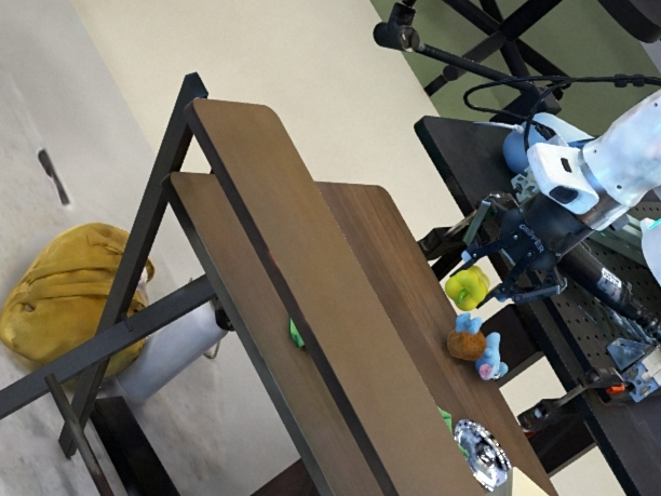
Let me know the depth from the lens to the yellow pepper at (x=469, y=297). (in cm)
around 239 cm
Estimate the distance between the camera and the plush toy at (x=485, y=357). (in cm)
around 249 cm
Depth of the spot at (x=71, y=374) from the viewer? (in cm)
around 257 cm
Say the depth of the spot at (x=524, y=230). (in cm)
around 235 cm
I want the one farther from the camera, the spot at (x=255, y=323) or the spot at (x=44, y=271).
the spot at (x=44, y=271)
